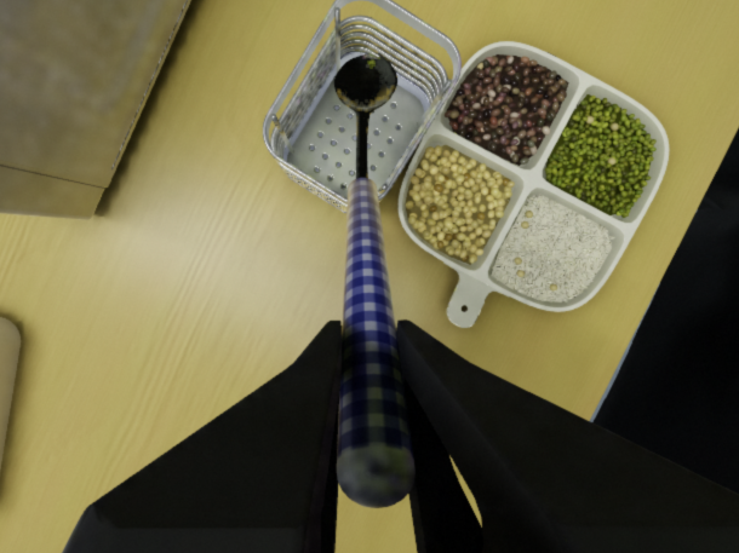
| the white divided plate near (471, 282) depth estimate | 34 cm. |
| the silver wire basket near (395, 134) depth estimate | 34 cm. |
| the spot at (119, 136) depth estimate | 30 cm. |
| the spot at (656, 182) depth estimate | 34 cm. |
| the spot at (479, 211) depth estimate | 34 cm. |
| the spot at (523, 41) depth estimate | 35 cm. |
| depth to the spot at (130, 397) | 35 cm. |
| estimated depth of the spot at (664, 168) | 34 cm. |
